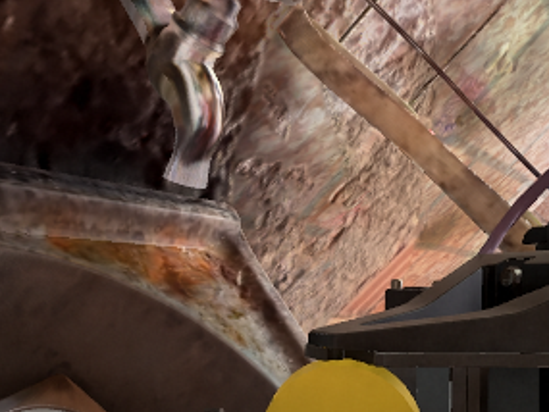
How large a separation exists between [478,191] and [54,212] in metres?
0.307

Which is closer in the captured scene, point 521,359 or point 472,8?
point 521,359

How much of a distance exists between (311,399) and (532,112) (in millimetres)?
873

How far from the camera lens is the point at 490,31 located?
62.9 cm

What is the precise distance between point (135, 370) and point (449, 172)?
293mm

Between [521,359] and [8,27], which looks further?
[8,27]

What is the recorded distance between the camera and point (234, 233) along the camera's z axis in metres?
0.572

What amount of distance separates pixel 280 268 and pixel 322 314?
259 millimetres

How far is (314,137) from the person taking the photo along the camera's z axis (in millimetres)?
598

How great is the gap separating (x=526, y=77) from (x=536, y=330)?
2.461 ft

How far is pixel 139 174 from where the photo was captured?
0.508 m

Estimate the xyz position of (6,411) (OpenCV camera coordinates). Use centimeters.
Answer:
(-17.6, 13.7, 40.8)

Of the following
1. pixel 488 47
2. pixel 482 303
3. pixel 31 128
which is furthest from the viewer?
pixel 488 47

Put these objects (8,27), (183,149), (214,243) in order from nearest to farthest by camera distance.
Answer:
(183,149)
(8,27)
(214,243)

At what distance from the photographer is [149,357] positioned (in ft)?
1.555

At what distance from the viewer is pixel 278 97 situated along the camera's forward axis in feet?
1.725

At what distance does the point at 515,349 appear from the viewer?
0.343ft

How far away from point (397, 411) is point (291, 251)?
0.657 m

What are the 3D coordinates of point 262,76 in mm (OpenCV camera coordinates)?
(-8, -111, 498)

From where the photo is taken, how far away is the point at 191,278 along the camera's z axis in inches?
20.00

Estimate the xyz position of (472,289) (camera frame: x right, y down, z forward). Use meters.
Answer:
(0.053, 0.023, 0.148)

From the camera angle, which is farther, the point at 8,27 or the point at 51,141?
the point at 51,141

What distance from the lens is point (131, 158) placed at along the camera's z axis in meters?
0.493
